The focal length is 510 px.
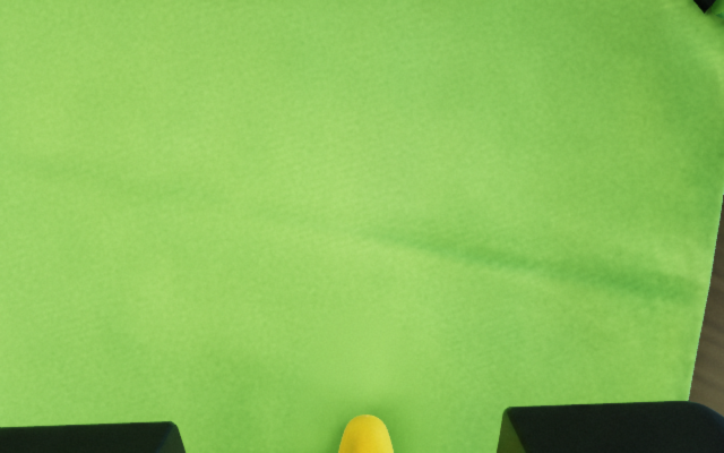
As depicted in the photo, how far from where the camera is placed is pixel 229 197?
0.522ft

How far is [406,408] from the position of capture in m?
0.154

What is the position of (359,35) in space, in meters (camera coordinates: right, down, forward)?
(-0.001, -0.060, 0.162)

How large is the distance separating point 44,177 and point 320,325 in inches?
3.85

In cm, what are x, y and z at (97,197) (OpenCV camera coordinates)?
(-8.2, -0.9, 16.0)

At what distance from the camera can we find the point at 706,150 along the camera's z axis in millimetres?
157

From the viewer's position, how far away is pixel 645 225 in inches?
6.14

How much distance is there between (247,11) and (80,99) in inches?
2.33

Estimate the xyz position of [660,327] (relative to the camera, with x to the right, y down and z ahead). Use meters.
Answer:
(0.089, 0.030, 0.154)

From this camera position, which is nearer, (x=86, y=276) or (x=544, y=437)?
(x=544, y=437)

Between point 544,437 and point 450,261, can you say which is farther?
point 450,261

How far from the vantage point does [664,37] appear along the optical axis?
0.160 m

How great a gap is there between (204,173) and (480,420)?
0.369 ft

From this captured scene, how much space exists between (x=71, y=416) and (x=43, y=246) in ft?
0.172

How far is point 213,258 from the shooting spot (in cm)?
15.8

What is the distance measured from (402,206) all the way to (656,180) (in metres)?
0.078

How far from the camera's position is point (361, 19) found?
0.533 ft

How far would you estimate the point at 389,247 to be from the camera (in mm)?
157

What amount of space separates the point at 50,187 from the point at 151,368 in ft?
0.212

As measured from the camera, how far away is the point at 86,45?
163 mm
